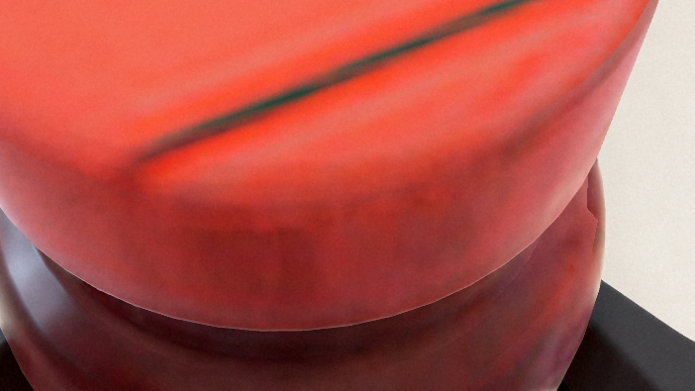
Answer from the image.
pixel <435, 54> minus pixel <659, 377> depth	-2.8 cm
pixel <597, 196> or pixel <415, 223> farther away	pixel <597, 196>
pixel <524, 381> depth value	6.8 cm
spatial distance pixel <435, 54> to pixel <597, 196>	3.5 cm
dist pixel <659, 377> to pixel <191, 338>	3.8 cm
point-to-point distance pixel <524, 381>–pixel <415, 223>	2.8 cm
